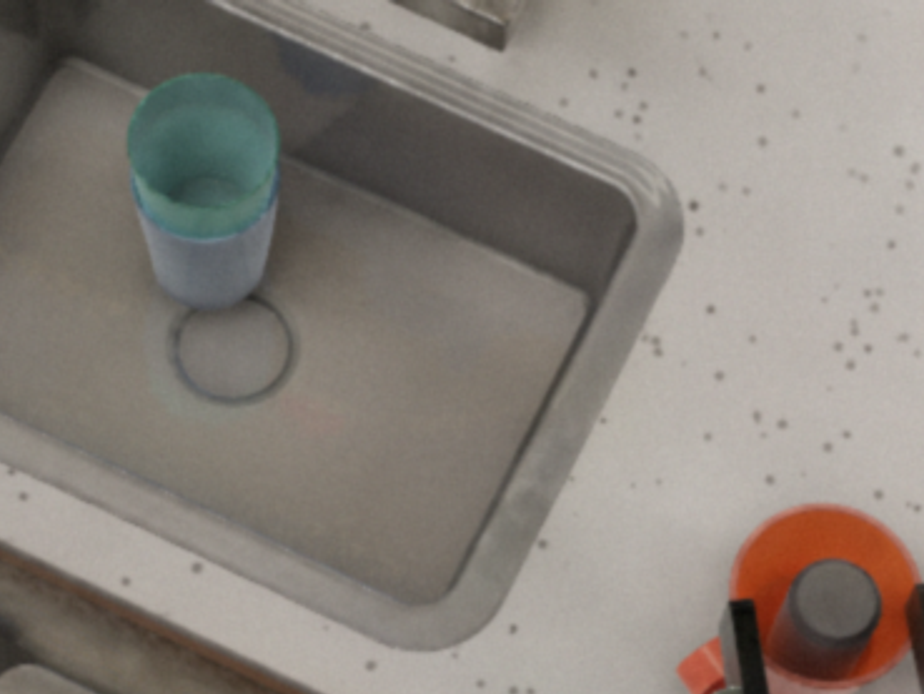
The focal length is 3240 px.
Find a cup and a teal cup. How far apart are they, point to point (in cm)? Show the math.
Cup: at (211, 286), depth ≈ 107.4 cm
Teal cup: at (214, 154), depth ≈ 107.0 cm
Difference across the image ≈ 4.4 cm
Depth difference = 107.4 - 107.0 = 0.4 cm
Total distance = √(difference across the image² + depth difference²) = √(4.4² + 0.4²) = 4.4 cm
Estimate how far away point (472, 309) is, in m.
1.10
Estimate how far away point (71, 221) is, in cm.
110.6
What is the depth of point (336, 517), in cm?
107.4
